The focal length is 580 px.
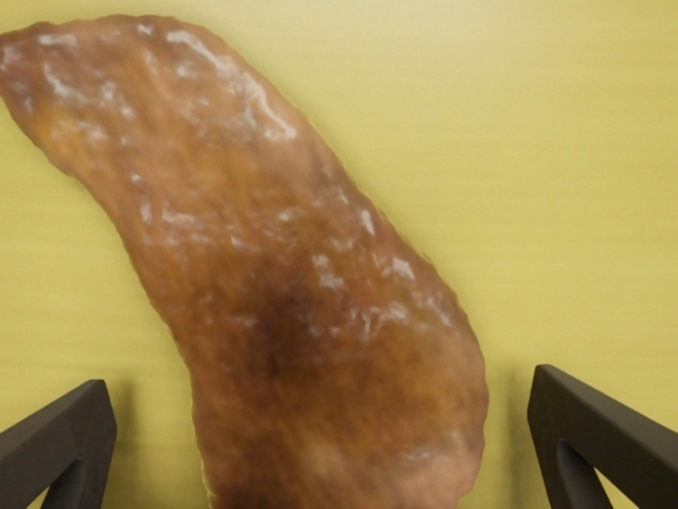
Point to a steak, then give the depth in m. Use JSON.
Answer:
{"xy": [208, 217], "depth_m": 0.109}

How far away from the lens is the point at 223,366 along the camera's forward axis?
0.118 metres

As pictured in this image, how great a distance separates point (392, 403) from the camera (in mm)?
121

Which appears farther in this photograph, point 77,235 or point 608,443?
point 77,235

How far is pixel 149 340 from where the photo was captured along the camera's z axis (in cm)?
13.1

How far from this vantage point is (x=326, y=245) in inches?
4.40

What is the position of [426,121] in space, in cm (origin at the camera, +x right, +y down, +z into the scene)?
(1.8, -2.7, 11.9)

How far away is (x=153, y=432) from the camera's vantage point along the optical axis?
13.7cm

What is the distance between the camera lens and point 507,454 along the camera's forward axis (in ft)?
0.465

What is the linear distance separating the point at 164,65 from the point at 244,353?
5.6 centimetres

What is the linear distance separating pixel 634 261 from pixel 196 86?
0.100m

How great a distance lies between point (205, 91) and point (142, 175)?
0.020 metres

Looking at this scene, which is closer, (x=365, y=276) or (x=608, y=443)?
(x=608, y=443)

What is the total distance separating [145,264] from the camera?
0.110 m

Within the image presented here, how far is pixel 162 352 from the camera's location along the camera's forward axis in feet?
0.432

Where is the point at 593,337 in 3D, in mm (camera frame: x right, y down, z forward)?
(59, 19, 134)

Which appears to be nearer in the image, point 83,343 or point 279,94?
point 279,94

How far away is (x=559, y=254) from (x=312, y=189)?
0.059 m
